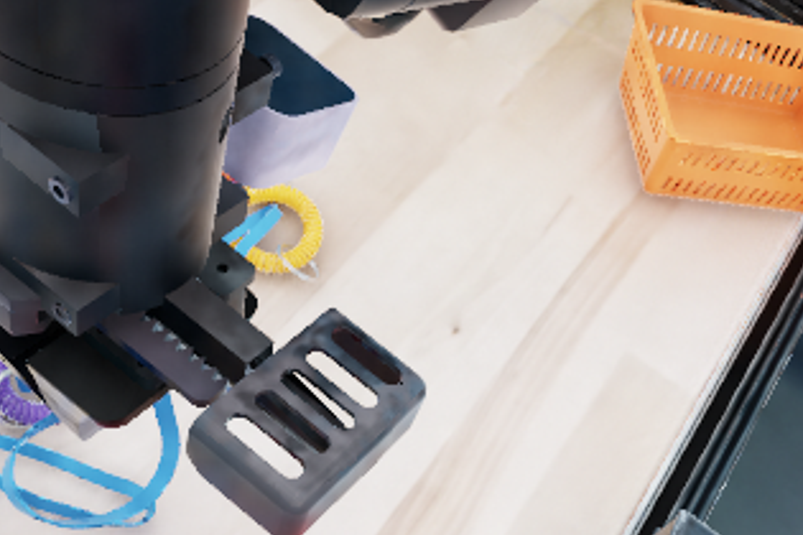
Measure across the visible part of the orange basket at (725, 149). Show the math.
Actual span ≈ 11.6 cm
Edges: (748, 205), (778, 23)
Span in pixels = √((778 − 748)² + (205 − 23)²) = 184 px
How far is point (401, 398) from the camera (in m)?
0.268
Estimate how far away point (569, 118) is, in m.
0.643
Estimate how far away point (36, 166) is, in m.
0.213
